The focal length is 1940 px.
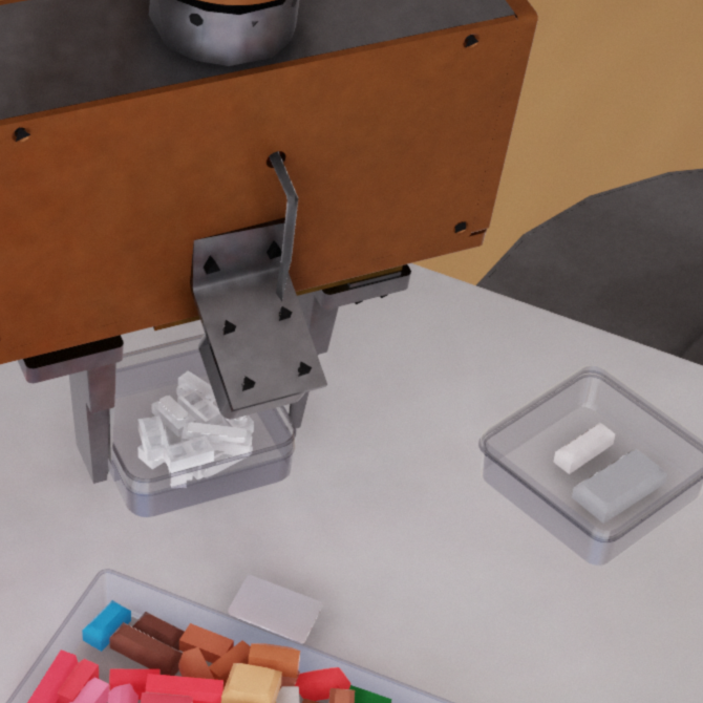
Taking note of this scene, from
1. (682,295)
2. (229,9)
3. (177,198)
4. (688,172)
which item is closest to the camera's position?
(229,9)

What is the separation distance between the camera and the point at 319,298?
55.0 cm

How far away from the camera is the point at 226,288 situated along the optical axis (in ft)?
1.686

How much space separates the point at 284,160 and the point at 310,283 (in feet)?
0.167

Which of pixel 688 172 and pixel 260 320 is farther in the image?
pixel 688 172

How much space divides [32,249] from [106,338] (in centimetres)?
5.4

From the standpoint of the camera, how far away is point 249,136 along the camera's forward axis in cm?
48.1

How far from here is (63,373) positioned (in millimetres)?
522

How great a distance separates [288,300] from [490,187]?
2.61 inches

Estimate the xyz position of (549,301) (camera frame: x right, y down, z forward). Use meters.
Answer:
(0.130, -0.033, 1.284)

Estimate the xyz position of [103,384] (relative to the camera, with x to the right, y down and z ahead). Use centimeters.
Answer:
(-7.0, 0.9, 54.2)

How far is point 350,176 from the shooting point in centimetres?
50.8

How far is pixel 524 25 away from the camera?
1.621 feet

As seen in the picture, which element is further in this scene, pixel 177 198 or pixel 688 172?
pixel 688 172

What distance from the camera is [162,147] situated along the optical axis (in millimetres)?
471

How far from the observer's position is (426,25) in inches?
19.13

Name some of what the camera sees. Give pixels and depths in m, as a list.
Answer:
- small clear plastic box (603, 468): 0.602 m

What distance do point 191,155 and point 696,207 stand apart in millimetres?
936
